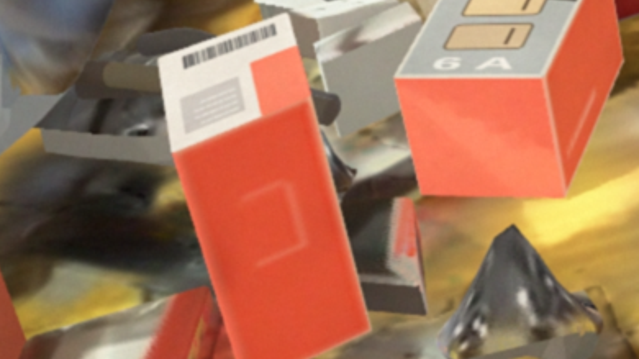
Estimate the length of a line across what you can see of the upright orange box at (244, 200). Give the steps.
True size ≈ 4.4 cm
Endpoints: (191, 215), (332, 176)
Apparent size = sqrt((332 - 191)^2 + (215 - 176)^2) = 146 px
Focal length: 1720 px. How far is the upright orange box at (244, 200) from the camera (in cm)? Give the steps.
Distance = focal length * true size / apparent size = 1720 * 4.4 / 146 = 51.8 cm
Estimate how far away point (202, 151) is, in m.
0.49
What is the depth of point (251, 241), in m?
0.51
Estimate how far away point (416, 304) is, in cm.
54.2
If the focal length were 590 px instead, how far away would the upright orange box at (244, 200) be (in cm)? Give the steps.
Distance = focal length * true size / apparent size = 590 * 4.4 / 146 = 17.8 cm
